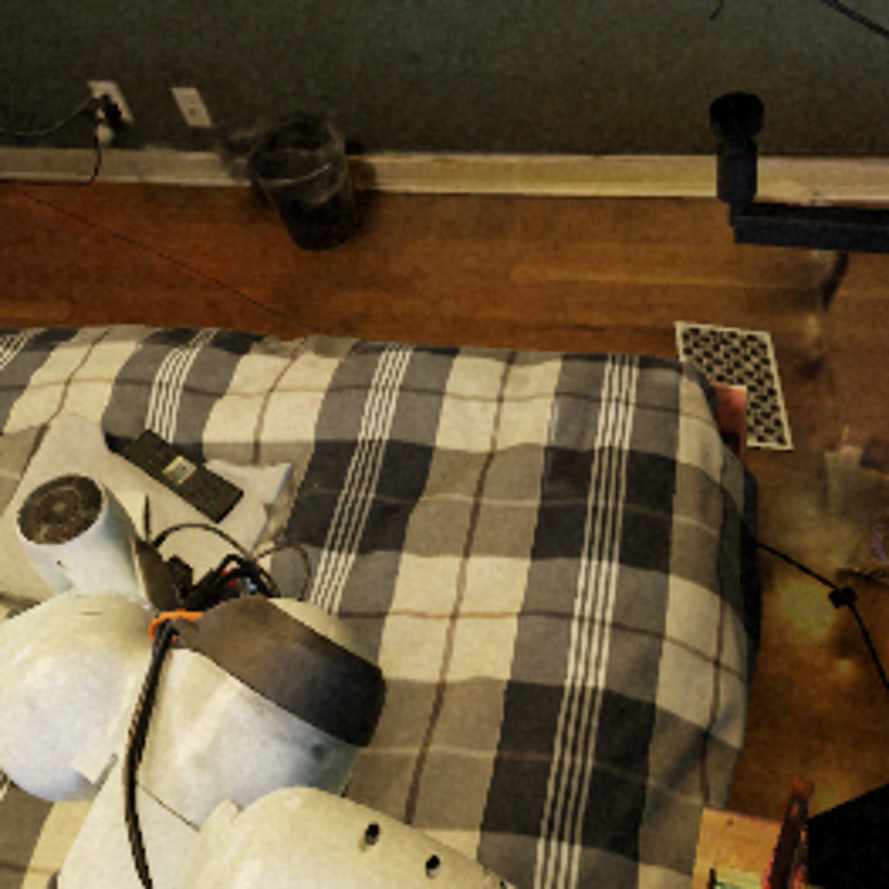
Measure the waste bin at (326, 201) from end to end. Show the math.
Physical size ≈ 30.7 cm
Edge pixels: (291, 122), (312, 249)
Size in the image = √((312 - 291)² + (249 - 122)²) = 129 px
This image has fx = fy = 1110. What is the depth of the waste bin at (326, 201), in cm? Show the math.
Depth = focal length · physical size / size in the image = 1110 · 30.7 / 129 = 264.2 cm
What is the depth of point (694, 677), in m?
1.176
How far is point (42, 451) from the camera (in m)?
1.417
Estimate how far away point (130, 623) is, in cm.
62.7
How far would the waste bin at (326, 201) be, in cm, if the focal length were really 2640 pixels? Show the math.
Depth = focal length · physical size / size in the image = 2640 · 30.7 / 129 = 628.3 cm
